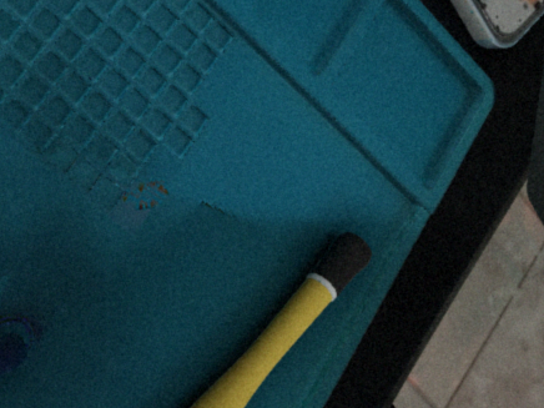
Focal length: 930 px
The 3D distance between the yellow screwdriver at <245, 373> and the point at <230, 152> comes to 6 centimetres.
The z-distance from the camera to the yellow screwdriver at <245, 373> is 26 centimetres.
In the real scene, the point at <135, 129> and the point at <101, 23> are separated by 3 centimetres, point to point.
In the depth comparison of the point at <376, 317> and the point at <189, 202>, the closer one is the point at <189, 202>.
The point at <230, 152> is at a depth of 26 centimetres.
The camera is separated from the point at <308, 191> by 28 centimetres.
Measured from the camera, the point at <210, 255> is 26 centimetres away.
